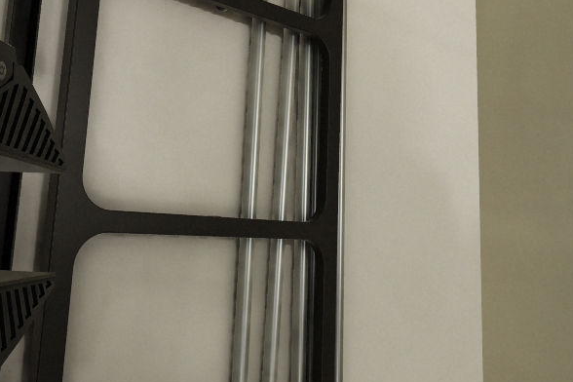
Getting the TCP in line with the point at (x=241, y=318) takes 6 cm right and 5 cm down.
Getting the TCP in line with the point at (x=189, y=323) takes 3 cm right and 5 cm down.
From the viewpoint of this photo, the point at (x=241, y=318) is 35 cm away.
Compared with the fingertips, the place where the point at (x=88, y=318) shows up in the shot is lower.
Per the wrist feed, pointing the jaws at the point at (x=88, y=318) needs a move down.
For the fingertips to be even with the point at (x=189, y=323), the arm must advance 15 cm.
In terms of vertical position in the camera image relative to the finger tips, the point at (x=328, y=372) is further down.
